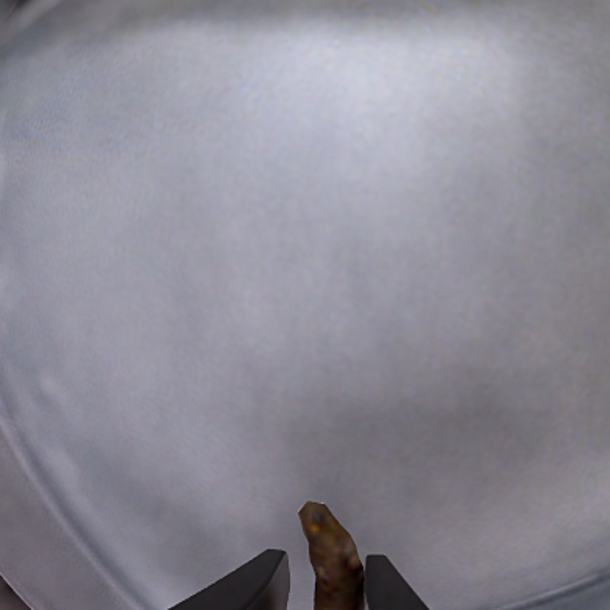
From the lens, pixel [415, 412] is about 9.2 cm away.
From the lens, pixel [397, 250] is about 8.5 cm away.
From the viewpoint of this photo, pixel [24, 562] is 12.5 cm away.
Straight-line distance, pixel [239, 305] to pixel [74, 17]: 12.4 cm.
